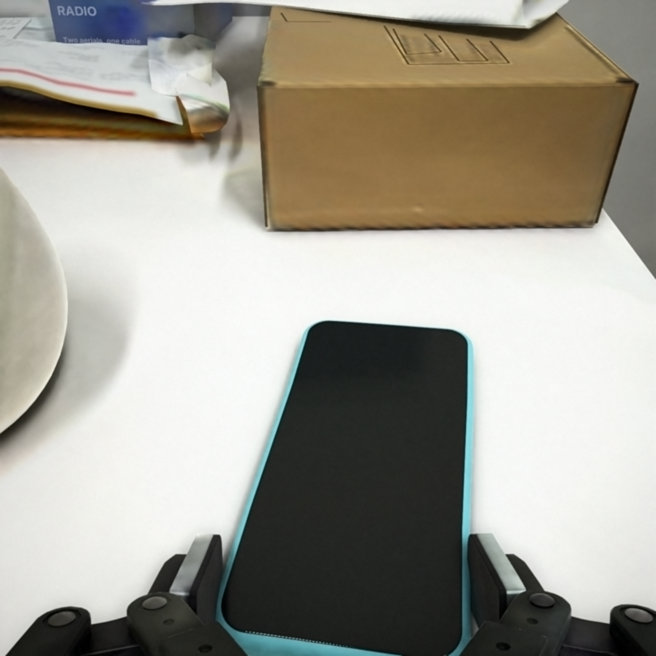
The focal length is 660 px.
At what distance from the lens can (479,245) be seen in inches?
13.88

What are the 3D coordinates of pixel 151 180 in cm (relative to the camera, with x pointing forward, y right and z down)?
(41.0, -10.9, -9.1)

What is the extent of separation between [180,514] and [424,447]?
8.5cm

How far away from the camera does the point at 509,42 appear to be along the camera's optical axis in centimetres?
36.6

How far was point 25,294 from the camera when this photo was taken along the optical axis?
8.60 inches

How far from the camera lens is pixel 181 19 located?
0.583 metres

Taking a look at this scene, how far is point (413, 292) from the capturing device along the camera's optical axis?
319mm

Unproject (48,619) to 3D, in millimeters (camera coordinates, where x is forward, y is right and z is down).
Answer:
(140, -59, 62)

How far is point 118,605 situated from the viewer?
0.640 ft

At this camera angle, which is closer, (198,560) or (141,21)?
(198,560)

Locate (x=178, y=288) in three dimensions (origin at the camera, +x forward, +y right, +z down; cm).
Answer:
(32.0, -7.2, -1.9)

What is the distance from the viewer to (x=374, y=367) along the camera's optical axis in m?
0.257

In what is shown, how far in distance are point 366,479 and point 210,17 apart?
1.798 ft

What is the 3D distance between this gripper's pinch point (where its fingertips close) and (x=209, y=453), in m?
0.066

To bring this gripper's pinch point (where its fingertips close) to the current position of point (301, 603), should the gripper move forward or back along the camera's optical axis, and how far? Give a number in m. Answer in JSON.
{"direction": "back", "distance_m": 0.020}

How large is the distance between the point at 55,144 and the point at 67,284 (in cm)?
17.6

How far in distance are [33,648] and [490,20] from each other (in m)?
0.363

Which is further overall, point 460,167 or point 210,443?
point 460,167

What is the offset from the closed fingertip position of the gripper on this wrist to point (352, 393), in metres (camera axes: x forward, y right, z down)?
(0.045, 0.004, -0.043)

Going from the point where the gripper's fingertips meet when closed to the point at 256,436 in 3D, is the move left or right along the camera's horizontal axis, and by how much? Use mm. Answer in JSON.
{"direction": "left", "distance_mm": 32}

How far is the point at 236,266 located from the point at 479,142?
137 millimetres

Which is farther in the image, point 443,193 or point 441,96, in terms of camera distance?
point 443,193

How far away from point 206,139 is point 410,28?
157mm

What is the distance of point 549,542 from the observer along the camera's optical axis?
8.36 inches

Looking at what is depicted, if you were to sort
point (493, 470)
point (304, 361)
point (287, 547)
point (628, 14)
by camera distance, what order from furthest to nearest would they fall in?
point (628, 14), point (304, 361), point (493, 470), point (287, 547)

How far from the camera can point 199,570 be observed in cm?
16.6

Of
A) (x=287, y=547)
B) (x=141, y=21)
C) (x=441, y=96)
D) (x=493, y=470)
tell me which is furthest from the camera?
(x=141, y=21)
